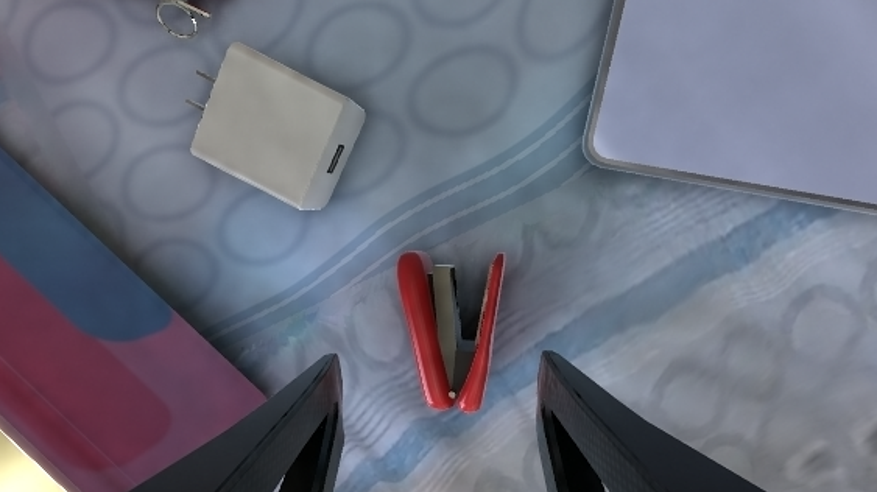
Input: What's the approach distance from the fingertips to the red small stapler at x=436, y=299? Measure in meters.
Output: 0.049 meters.
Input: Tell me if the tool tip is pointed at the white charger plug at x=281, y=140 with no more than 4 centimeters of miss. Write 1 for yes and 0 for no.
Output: 0
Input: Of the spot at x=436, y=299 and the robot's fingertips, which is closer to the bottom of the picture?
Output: The robot's fingertips.
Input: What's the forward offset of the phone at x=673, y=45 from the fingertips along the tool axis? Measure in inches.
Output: 3.1 inches.
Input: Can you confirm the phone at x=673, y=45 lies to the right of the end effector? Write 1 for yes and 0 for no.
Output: 1
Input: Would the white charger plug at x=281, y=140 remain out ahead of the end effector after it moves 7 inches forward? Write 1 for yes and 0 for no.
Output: 0
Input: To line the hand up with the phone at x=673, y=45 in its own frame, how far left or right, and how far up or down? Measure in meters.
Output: Right by 0.091 meters / up by 0.083 meters.
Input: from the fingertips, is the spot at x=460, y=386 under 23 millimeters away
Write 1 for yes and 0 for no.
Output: 0
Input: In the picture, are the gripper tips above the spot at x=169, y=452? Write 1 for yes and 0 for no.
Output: 1.
